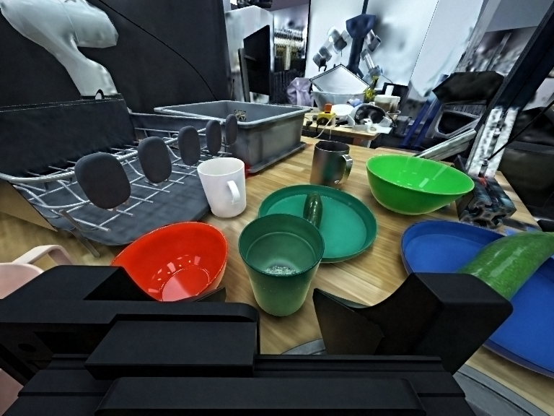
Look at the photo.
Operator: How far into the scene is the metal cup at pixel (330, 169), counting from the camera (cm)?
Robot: about 35.9 centimeters
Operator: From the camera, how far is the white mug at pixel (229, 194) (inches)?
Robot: about 11.0 inches
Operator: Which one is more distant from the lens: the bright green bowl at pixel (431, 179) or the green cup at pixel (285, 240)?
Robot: the bright green bowl
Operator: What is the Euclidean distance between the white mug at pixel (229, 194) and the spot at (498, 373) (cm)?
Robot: about 33.1 centimeters
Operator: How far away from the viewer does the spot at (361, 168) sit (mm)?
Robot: about 486 millimeters
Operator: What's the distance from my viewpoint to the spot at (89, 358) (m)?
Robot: about 0.032 meters
